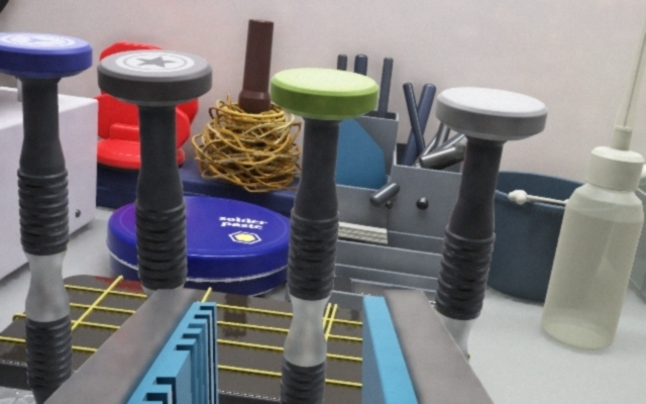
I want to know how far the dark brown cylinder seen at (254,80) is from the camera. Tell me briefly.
41.4 centimeters from the camera.

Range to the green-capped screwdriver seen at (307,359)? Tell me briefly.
Around 14.3 centimeters.

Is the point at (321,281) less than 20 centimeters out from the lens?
Yes

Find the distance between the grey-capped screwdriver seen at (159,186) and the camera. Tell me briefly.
12.8 centimeters from the camera.

